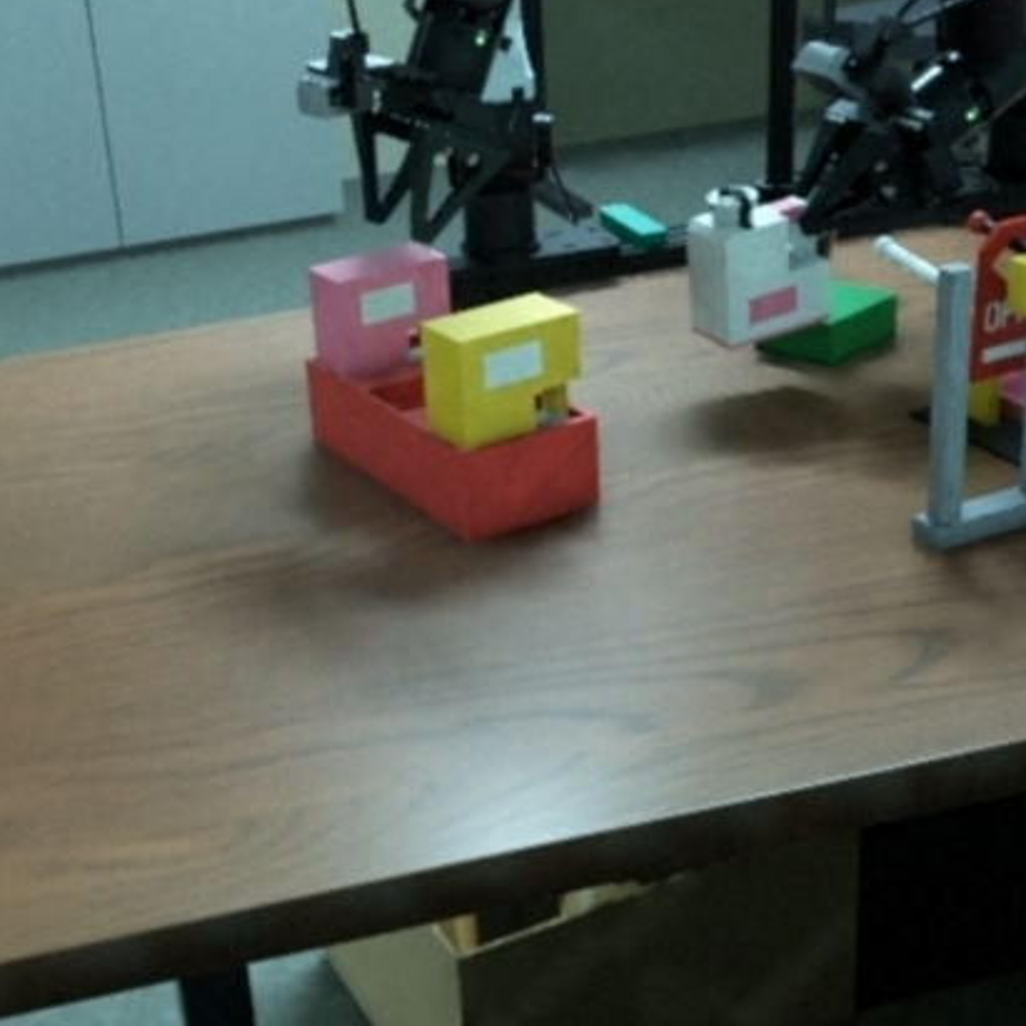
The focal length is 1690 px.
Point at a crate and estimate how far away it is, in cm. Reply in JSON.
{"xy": [393, 443], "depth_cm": 109.1}
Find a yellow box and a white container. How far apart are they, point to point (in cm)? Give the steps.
Yellow box: pixel (517, 345), depth ≈ 100.7 cm
White container: pixel (742, 290), depth ≈ 114.9 cm
Offset across the image ≈ 18.0 cm
Depth offset = 114.9 - 100.7 = 14.2 cm
Total distance = √(offset across the image² + depth offset²) = √(18.0² + 14.2²) = 22.9 cm
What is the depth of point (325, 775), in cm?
81.5
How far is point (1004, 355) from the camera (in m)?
0.984
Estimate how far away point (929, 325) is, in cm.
128.8
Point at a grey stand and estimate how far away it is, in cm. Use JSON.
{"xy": [1019, 420], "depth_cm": 109.8}
